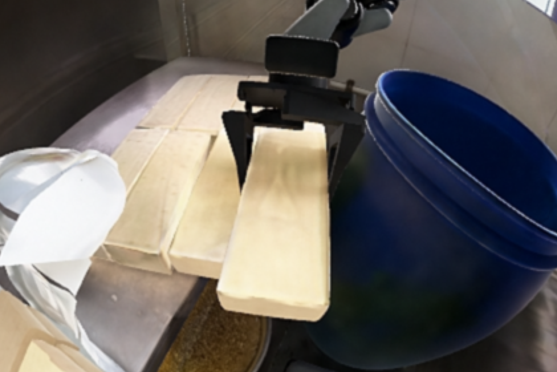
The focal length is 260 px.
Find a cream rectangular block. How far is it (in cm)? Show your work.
Position in the image: (275, 238)
Endpoints: (234, 215), (328, 224)
Apparent size = √((328 - 234)² + (224 - 215)²) = 94 px
Real size ≈ 7.6 cm
Depth = focal length · real size / apparent size = 260 · 7.6 / 94 = 21.0 cm
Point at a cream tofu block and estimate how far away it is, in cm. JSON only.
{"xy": [133, 152], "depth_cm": 34.5}
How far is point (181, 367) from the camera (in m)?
0.65
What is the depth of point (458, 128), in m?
0.57
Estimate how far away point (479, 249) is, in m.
0.24
